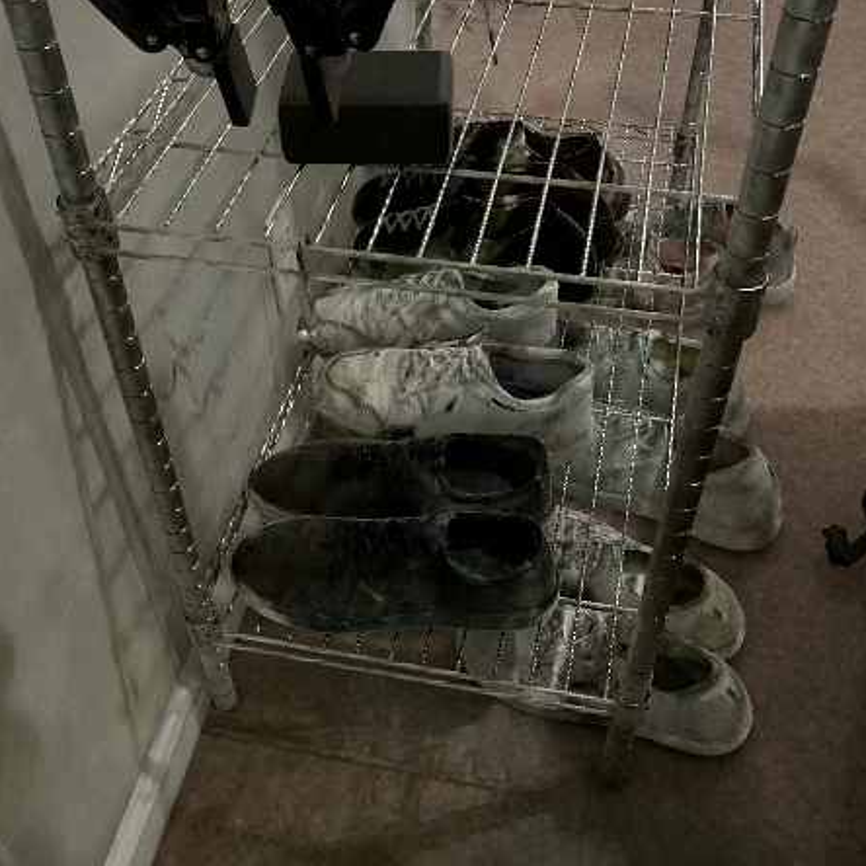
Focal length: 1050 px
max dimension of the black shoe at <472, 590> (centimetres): 28.3
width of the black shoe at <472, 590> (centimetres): 9.4
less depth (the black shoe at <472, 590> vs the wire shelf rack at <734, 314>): wire shelf rack
